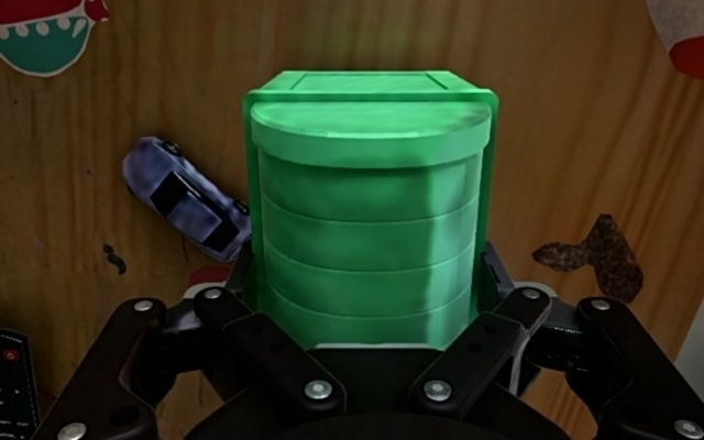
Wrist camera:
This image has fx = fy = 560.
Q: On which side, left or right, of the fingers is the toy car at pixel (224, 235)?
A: Left.
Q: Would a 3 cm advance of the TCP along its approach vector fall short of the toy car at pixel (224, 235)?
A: Yes.
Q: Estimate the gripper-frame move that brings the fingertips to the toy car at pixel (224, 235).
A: 7.3 cm left / 2.6 cm down / 7.2 cm forward.
